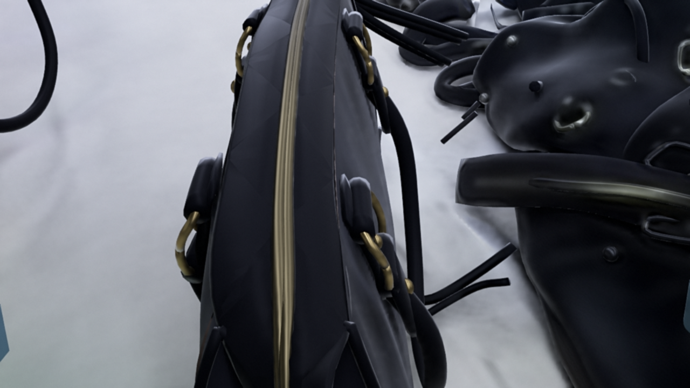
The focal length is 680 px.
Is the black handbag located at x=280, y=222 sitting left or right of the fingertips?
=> Left.
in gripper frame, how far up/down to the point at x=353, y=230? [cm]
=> 5.0 centimeters down.
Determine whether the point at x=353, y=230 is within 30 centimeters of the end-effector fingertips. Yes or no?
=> Yes.
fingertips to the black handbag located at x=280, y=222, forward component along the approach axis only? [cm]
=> 11.7 centimeters.
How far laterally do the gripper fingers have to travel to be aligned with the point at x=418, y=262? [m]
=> 0.054 meters right.
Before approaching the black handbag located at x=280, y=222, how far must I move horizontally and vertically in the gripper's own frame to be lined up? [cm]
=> 1.6 centimeters left / 4.0 centimeters down.
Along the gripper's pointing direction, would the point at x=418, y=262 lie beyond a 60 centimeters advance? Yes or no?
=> No.
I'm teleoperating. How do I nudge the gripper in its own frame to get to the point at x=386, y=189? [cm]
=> 3.3 centimeters right / 8.7 centimeters down / 29.1 centimeters forward.
